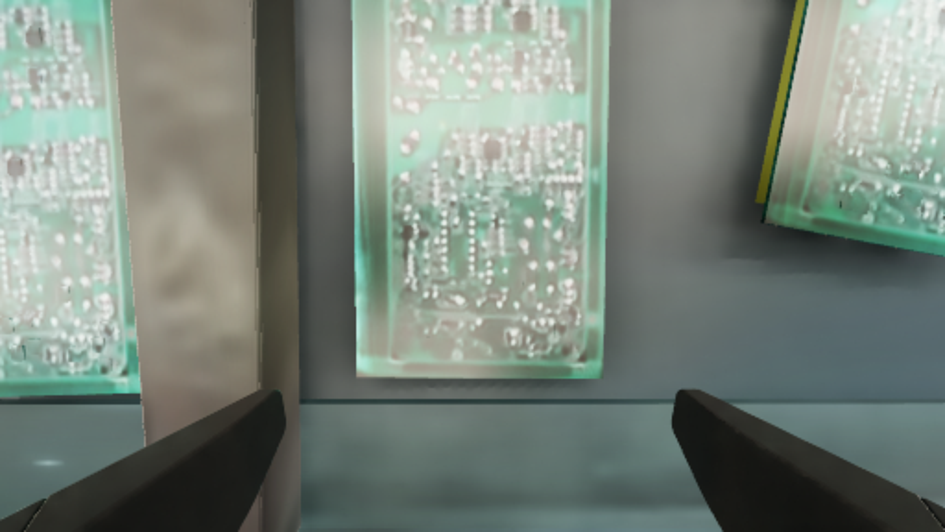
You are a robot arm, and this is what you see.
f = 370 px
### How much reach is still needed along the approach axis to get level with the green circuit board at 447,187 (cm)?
About 5.4cm along the axis.

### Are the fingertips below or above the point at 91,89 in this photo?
In the photo, the fingertips are below the point at 91,89.

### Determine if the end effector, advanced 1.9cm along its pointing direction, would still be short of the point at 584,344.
Yes.

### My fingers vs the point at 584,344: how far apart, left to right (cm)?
Looks like 3.6cm to the right.

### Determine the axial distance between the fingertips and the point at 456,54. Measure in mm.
Around 65mm to go.

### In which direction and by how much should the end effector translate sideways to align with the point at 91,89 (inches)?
Around 5.0in to the left.

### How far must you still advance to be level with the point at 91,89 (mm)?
62mm or so.

